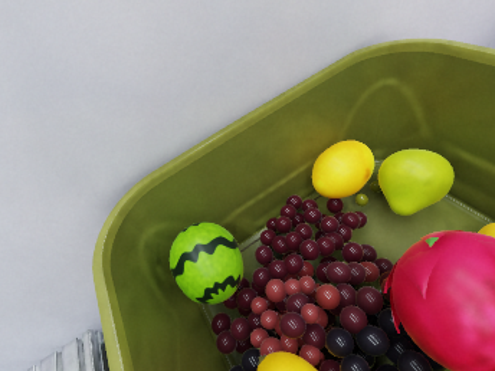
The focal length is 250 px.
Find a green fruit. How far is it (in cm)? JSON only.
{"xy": [406, 184], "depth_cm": 26.7}
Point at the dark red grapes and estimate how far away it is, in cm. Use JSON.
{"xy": [327, 226], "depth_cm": 29.4}
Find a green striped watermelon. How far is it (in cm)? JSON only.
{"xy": [207, 263], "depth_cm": 22.5}
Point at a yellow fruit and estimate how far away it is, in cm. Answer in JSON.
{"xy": [338, 171], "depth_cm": 29.6}
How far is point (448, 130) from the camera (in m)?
0.284
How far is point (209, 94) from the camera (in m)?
0.226
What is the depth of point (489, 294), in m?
0.134
